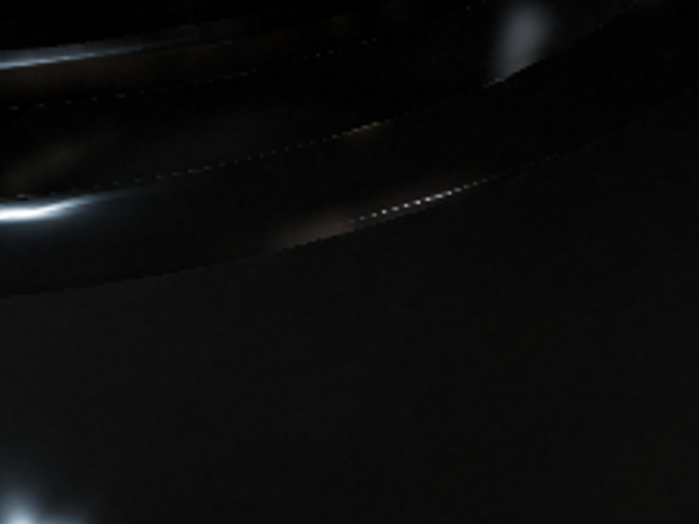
Input: Which one is closer to the lens, the spot at pixel <644, 258> or the spot at pixel <575, 506>, in this image? Answer in a sentence.
Output: Of the spot at pixel <644, 258> and the spot at pixel <575, 506>, the one in front from the camera's view is the spot at pixel <575, 506>.
Input: Can you measure the spot at pixel <396, 484> to the spot at pixel <568, 202>? Reply in plain English.
Output: Straight-line distance, the spot at pixel <396, 484> to the spot at pixel <568, 202>: 0.039 m.
Input: Which one is more in the foreground, the spot at pixel <396, 484> or the spot at pixel <340, 186>? Answer in a sentence.
Output: Looking at the spot at pixel <396, 484> and the spot at pixel <340, 186>, the camera sits closer to the spot at pixel <396, 484>.
Input: The spot at pixel <568, 202> — depth? Answer in a sentence.
Output: The spot at pixel <568, 202> is at a depth of 0.101 m.
Input: Tell me how far into the scene the spot at pixel <606, 409> sits, measured from the camera. Answer in a sentence.
Output: The spot at pixel <606, 409> is at a depth of 0.075 m.
Input: Find the distance between the spot at pixel <449, 453> and the camera. Answer in a sentence.
Output: The camera is separated from the spot at pixel <449, 453> by 0.073 m.
Input: Estimate the real-world distance between the spot at pixel <644, 258> and the spot at pixel <449, 453>. Answer in a sentence.
Output: Taking depth into account, the spot at pixel <644, 258> and the spot at pixel <449, 453> are 0.028 m apart.
